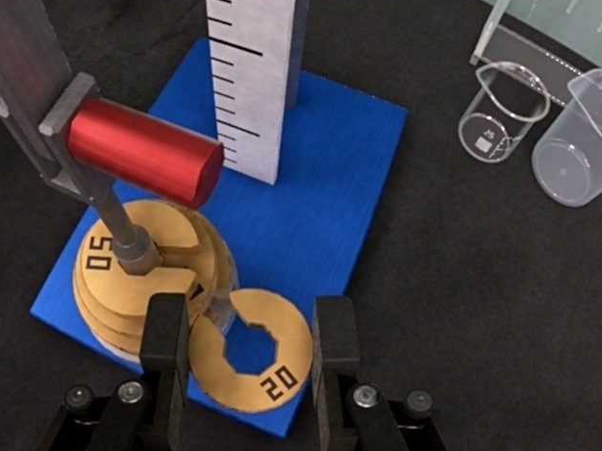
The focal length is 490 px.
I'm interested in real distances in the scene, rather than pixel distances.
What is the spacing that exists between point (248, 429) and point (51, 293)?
10.8 centimetres

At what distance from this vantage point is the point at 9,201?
23.3 centimetres

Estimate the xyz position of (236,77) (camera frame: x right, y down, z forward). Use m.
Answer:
(-0.023, -0.054, 0.172)

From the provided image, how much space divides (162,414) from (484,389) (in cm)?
18.5

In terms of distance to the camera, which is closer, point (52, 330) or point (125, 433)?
point (125, 433)

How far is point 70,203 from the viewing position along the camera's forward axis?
236 millimetres

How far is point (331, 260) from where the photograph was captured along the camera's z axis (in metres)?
0.23

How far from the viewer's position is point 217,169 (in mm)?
72

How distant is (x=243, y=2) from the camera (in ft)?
0.45

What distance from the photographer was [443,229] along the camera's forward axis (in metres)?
0.25

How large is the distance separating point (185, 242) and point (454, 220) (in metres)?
0.16

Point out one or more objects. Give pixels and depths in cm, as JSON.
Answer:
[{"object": "plastic measuring beaker", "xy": [590, 163], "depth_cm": 22.5}, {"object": "stem", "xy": [137, 262], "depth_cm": 12.4}, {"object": "slotted mass", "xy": [216, 376], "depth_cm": 10.6}, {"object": "clear pipette stand", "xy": [498, 37], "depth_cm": 30.0}, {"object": "pin", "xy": [152, 166], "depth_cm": 6.6}]

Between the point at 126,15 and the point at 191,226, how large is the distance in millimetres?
220

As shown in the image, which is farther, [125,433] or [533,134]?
[533,134]

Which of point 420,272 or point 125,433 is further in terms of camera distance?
point 420,272

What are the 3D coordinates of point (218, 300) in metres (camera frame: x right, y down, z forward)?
(-0.027, 0.025, 0.161)

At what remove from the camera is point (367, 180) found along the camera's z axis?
243 millimetres

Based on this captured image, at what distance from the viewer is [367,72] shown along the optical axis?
0.942 ft
